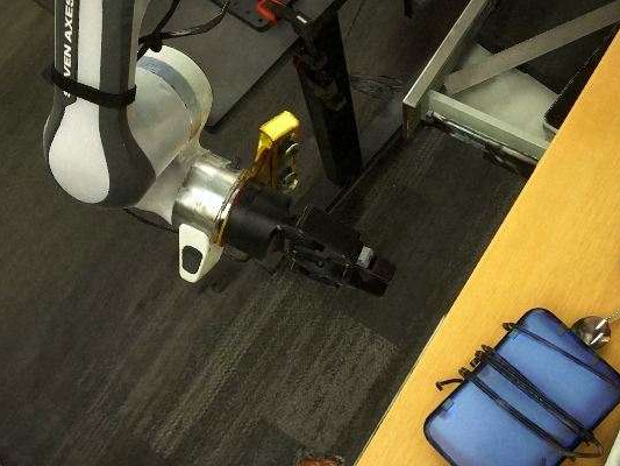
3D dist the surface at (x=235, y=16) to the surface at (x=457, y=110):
38.9 centimeters.
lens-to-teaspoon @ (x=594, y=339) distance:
59.1 centimeters.
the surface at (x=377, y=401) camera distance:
153.9 centimeters.
